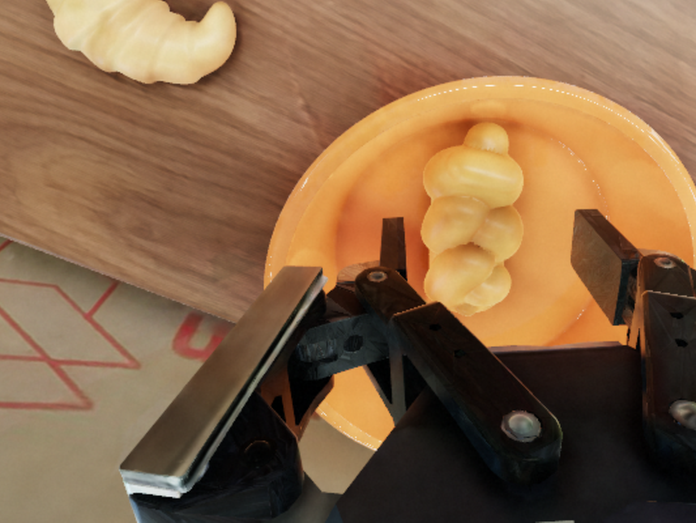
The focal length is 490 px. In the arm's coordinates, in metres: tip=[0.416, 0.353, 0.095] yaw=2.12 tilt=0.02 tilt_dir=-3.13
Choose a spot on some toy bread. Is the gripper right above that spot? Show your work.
Toy bread: pixel (482, 178)
Spot straight below the gripper: (480, 221)
Gap right in the picture ≈ 0.001 m
Gap up in the picture ≈ 0.017 m
Picture right, in the arm's axes = (cos(yaw), sin(yaw)) = (cos(2.12), sin(2.12)) = (-0.522, 0.853)
Picture up, in the arm's axes = (-sin(yaw), cos(yaw)) = (-0.853, -0.522)
Move = gap right × picture right + gap up × picture up = 0.001 × (-0.522, 0.853) + 0.017 × (-0.853, -0.522) = (-0.015, -0.008) m
New position = tip + move = (0.416, 0.353) + (-0.015, -0.008) = (0.401, 0.345) m
Distance to move = √((-0.015)² + (-0.008)²) = 0.017 m
Lined up (within 0.02 m)? 0.017 < 0.02, so yes
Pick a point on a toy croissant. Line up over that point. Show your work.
Toy croissant: pixel (145, 39)
Spot straight below the gripper: (480, 221)
Gap right in the picture ≈ -0.109 m
Gap up in the picture ≈ 0.067 m
Picture right, in the arm's axes = (cos(yaw), sin(yaw)) = (cos(2.12), sin(2.12)) = (-0.522, 0.853)
Picture up, in the arm's axes = (-sin(yaw), cos(yaw)) = (-0.853, -0.522)
Move = gap right × picture right + gap up × picture up = -0.109 × (-0.522, 0.853) + 0.067 × (-0.853, -0.522) = (0.000, -0.128) m
New position = tip + move = (0.416, 0.353) + (0.000, -0.128) = (0.416, 0.225) m
Distance to move = √(0.000² + (-0.128)²) = 0.128 m
Lined up before the move (within 0.02 m)? 0.128 ≥ 0.02, so no
